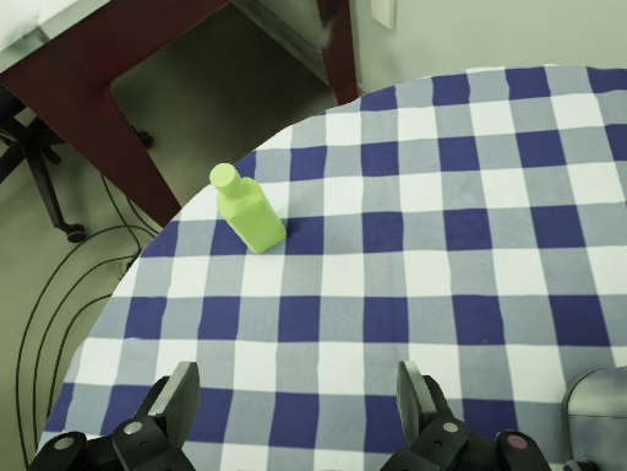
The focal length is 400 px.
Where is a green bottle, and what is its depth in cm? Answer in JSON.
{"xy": [261, 221], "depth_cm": 36.9}
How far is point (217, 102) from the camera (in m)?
1.534
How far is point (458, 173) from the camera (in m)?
0.412
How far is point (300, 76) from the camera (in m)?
1.513
